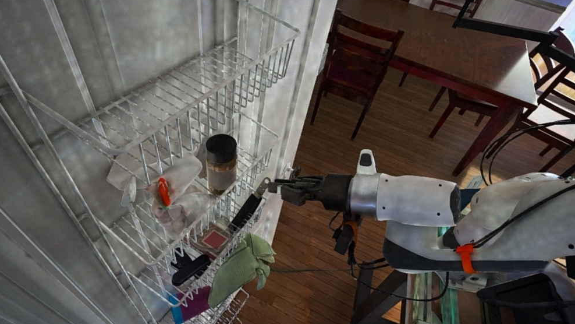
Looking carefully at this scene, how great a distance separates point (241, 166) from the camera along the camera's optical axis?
789 mm

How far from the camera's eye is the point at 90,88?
1.092 ft

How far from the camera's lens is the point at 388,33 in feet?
6.09

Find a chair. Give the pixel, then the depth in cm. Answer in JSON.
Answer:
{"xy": [361, 78], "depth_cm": 237.1}

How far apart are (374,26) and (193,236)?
1.68m

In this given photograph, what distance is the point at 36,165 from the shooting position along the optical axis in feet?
1.00

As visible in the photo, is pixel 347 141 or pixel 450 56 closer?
pixel 450 56

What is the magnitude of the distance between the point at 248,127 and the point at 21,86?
46.1 centimetres

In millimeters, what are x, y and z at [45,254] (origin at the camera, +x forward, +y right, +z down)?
(382, -296, 113)

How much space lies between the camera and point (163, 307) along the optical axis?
0.81 meters

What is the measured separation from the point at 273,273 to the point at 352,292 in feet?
1.48

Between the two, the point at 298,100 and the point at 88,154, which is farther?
the point at 298,100

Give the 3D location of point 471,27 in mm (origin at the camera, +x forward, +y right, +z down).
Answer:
(886, 516, -379)

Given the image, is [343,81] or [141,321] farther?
[343,81]

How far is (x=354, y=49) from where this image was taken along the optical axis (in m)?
2.16

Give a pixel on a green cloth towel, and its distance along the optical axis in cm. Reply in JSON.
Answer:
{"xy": [244, 266], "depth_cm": 84.0}

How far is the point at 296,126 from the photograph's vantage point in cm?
102.8

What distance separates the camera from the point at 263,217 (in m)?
1.27

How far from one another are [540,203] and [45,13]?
0.62 m
